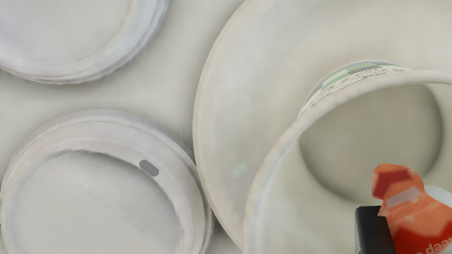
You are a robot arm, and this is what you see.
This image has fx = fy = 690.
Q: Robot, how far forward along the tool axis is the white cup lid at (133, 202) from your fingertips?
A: Looks like 4.1 inches.
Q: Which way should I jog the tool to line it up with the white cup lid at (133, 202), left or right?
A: Left!
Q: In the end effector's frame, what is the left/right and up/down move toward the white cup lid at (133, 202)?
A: It's 3.9 inches to the left and 1.2 inches down in the gripper's frame.
